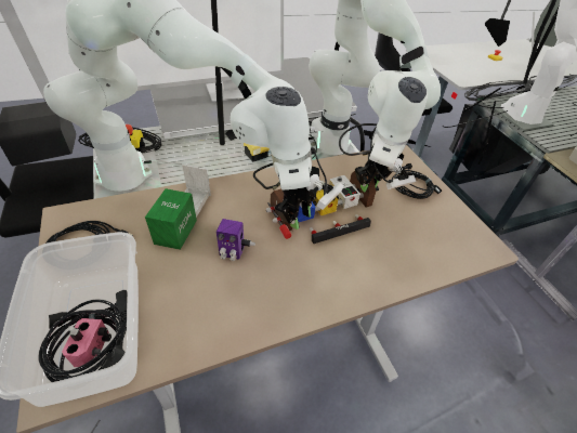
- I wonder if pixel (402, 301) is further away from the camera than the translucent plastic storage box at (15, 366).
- yes
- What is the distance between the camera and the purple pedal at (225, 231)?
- 894 mm
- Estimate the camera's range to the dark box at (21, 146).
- 1490 mm
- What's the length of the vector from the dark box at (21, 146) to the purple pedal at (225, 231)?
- 1113 mm
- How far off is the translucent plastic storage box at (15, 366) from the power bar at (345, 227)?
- 763 mm
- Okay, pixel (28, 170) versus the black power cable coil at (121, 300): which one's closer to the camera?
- the black power cable coil at (121, 300)
